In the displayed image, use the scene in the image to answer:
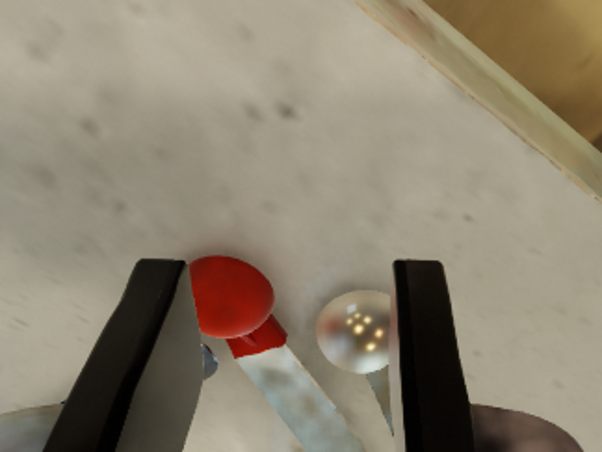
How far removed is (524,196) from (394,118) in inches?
1.27

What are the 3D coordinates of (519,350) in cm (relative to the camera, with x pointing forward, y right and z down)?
(17.3, 5.2, 3.0)

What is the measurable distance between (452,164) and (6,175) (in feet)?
0.302

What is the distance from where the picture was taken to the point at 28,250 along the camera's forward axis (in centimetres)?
16.9

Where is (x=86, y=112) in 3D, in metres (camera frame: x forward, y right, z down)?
(0.148, -0.042, -0.022)

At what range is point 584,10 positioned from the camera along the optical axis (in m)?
0.274

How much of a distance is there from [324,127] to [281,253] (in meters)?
0.033

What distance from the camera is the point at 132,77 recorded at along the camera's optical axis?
0.142 metres

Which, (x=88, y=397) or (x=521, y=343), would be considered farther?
(x=521, y=343)

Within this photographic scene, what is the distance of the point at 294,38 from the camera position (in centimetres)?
13.4

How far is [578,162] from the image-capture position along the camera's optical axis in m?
0.157

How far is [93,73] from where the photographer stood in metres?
0.143

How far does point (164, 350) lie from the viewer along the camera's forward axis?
0.088m

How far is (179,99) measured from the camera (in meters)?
0.144

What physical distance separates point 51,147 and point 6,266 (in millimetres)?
36

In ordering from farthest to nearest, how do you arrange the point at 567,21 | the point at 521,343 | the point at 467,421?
1. the point at 567,21
2. the point at 521,343
3. the point at 467,421

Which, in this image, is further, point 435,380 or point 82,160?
point 82,160

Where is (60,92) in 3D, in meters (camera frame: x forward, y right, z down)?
(0.146, -0.046, -0.026)

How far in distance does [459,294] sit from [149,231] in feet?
0.230

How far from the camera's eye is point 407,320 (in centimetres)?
8.5

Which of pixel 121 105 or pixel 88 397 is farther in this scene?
pixel 121 105

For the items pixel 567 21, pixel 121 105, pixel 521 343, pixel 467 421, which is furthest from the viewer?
pixel 567 21

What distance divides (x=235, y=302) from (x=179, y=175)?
29 mm
